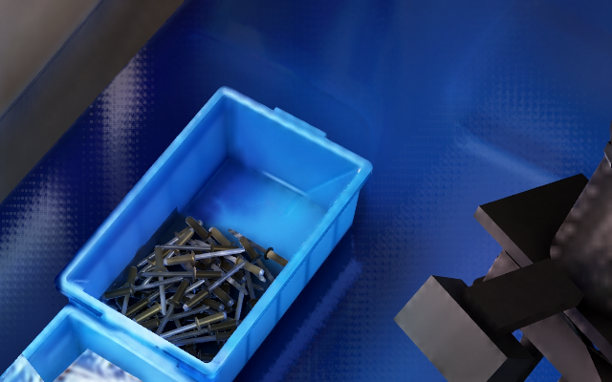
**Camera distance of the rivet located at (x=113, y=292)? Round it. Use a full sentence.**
The camera sees the rivet located at (x=113, y=292) at a depth of 87 centimeters.

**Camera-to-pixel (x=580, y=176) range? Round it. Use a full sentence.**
The depth of pixel (x=580, y=176) is 71 centimeters.

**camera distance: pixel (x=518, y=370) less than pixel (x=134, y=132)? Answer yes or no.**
Yes

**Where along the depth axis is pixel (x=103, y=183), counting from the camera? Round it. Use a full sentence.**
Looking through the camera, pixel (x=103, y=183) is about 92 centimeters away.

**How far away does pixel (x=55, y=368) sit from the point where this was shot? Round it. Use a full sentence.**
The z-distance from the camera to pixel (x=55, y=368) is 83 centimeters.

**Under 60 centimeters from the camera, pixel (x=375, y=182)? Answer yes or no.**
No

